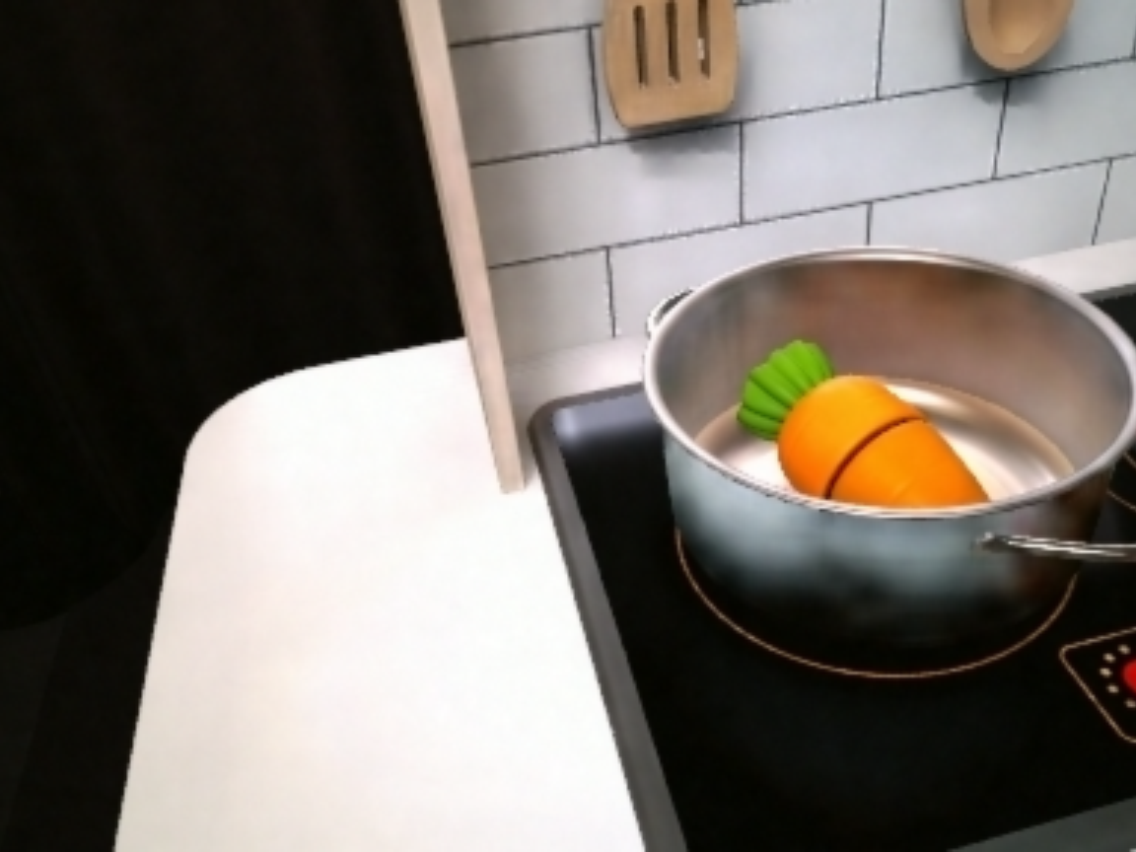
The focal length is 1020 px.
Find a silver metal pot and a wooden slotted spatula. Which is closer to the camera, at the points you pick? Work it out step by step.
Silver metal pot: at (945, 572), depth ≈ 22.1 cm
Wooden slotted spatula: at (619, 63), depth ≈ 30.1 cm
Comparison: 22.1 < 30.1
Closer: silver metal pot
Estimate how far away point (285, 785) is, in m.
0.233
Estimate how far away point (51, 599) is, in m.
1.088
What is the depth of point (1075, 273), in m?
0.395
